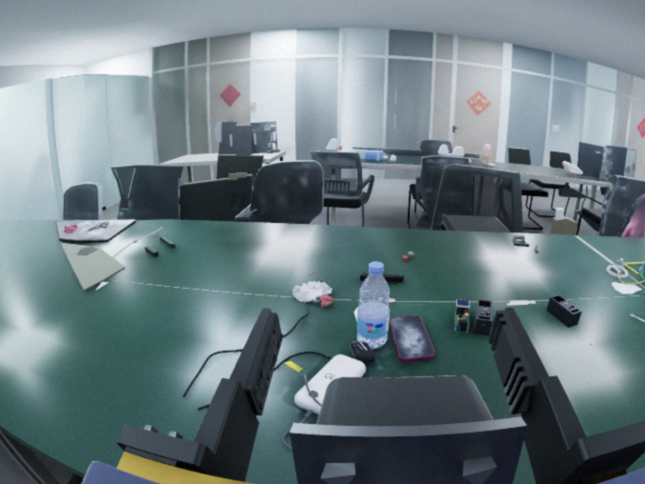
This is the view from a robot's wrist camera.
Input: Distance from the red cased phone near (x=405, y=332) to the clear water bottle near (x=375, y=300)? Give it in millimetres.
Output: 148 mm
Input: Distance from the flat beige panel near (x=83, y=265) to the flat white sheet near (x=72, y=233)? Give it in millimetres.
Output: 487 mm
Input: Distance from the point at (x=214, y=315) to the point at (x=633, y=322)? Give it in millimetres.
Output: 1169 mm
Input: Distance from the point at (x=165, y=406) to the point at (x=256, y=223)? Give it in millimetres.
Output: 1065 mm
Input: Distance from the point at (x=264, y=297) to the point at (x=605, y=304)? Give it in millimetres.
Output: 1021 mm
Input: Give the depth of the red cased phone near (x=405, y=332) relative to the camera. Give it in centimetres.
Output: 77.5 cm
